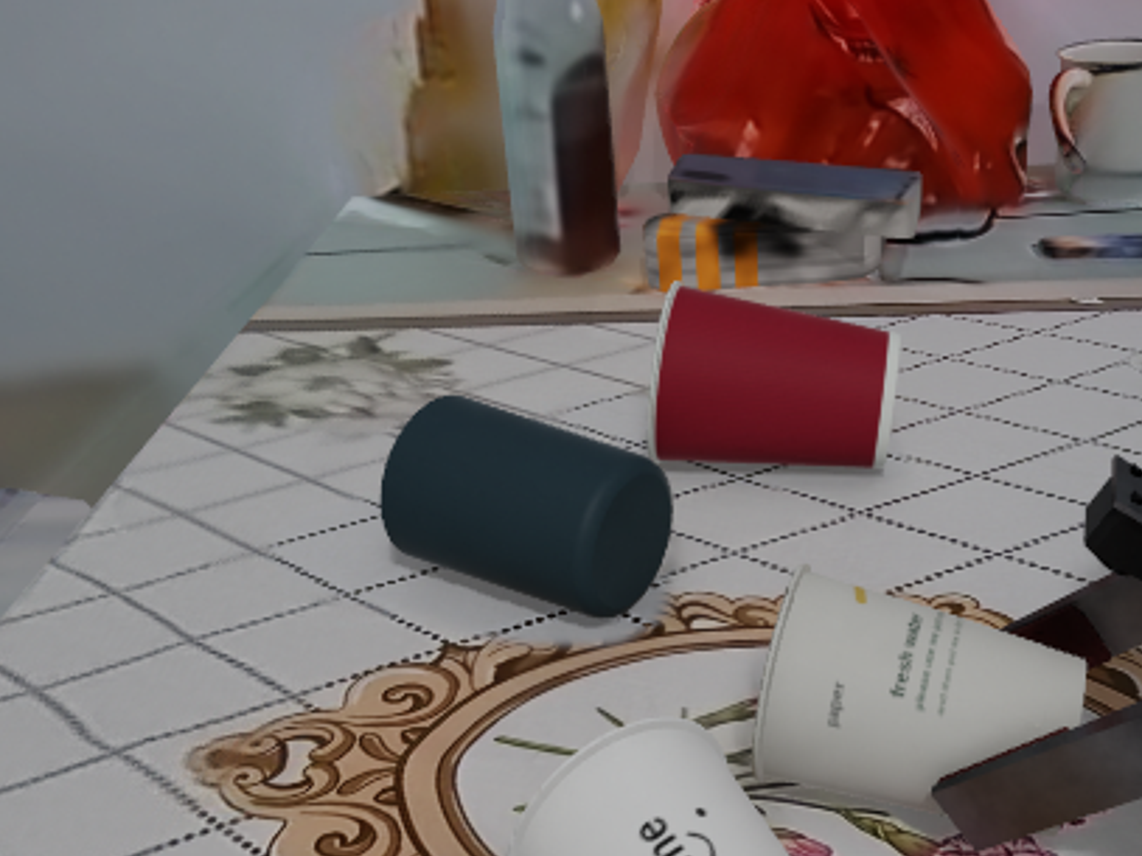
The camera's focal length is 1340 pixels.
Quick question, how long is the dark teal cup at pixel (453, 481)?
About 118mm.

Quick question, how long is the red paper cup at pixel (826, 402)?
About 107mm.

Grasp planning: width of the dark teal cup at pixel (453, 481)?
About 66mm.

gripper aperture needed for the red paper cup at pixel (826, 402)?
About 71mm.

Depth comparison between the white mug at pixel (1109, 141) and the dark teal cup at pixel (453, 481): which is farther?
The white mug.

Find the real distance, not the image one, between the dark teal cup at pixel (453, 481) and the white mug at pixel (1109, 141).
About 613mm.

